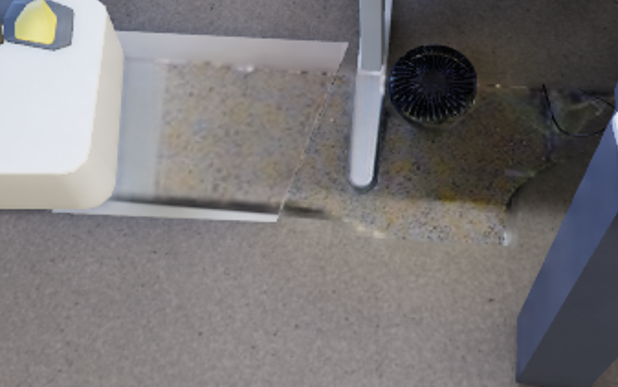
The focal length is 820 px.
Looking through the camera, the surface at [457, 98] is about one hundred ninety-five centimetres away.
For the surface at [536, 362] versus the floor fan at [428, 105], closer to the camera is the surface at [536, 362].
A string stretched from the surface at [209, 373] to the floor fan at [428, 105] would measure seventy-eight centimetres.
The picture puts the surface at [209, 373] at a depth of one hundred seventy-four centimetres.
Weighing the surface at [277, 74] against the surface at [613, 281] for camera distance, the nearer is the surface at [613, 281].
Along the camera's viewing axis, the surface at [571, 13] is two hundred ten centimetres out.
